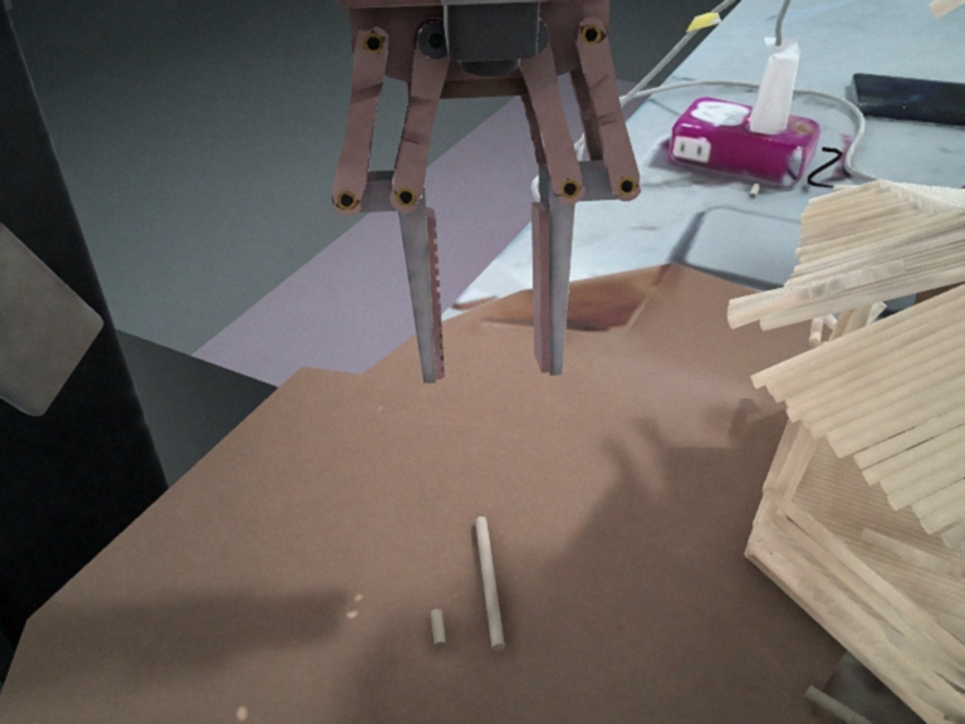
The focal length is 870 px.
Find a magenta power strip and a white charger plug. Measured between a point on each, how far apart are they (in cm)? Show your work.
Magenta power strip: pixel (750, 155), depth ~ 60.4 cm
White charger plug: pixel (763, 118), depth ~ 60.1 cm
Offset in the image plane ~ 2.6 cm
Depth offset = 60.4 - 60.1 = 0.3 cm
Straight-line distance = sqrt(offset in the image plane**2 + depth offset**2) = sqrt(2.6**2 + 0.3**2) = 2.6 cm
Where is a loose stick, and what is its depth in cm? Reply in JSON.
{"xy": [845, 710], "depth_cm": 30.0}
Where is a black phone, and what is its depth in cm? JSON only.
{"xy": [945, 109], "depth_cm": 68.7}
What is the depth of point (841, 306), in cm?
30.9
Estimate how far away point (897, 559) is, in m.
0.341
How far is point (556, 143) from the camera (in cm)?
27.1
